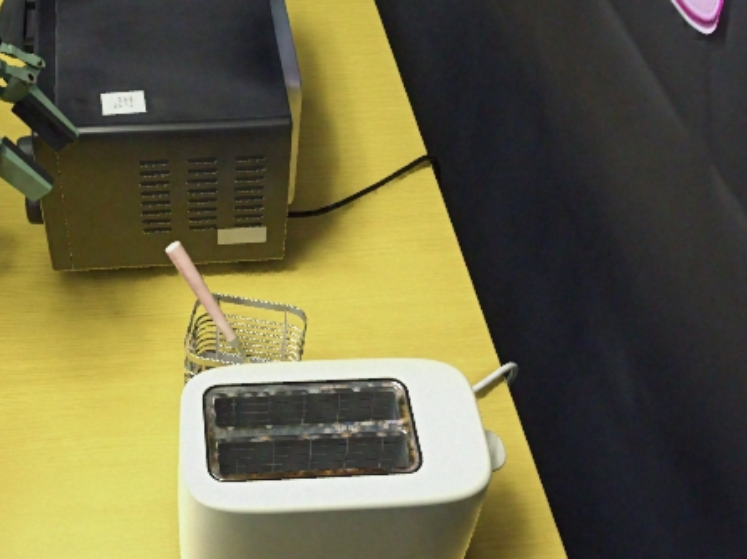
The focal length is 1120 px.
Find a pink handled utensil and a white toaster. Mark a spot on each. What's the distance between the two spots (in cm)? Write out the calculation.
Pink handled utensil: at (221, 323), depth ≈ 96.9 cm
White toaster: at (374, 517), depth ≈ 79.0 cm
Gap in the image plane ≈ 17.9 cm
Depth gap = 96.9 - 79.0 = 17.9 cm
Distance = √(gap in the image plane² + depth gap²) = √(17.9² + 17.9²) = 25.3 cm
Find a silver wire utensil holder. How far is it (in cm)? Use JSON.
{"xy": [262, 360], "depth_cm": 103.4}
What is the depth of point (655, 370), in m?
1.12
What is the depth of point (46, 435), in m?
1.00
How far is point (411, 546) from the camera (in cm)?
82.6
